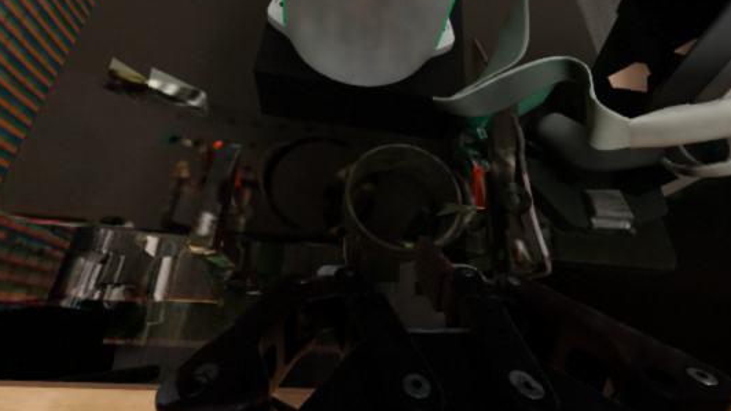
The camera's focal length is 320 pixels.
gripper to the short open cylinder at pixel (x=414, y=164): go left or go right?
right
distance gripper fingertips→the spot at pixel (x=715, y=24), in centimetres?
20.9 centimetres
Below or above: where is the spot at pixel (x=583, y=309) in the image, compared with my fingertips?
below
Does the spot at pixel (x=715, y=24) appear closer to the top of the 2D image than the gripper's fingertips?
yes
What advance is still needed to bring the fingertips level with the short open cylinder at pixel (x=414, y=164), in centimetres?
15.4 centimetres
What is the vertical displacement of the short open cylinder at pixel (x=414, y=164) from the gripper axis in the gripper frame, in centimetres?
up by 1.9 centimetres
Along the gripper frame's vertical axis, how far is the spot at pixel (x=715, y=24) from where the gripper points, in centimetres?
up by 11.5 centimetres
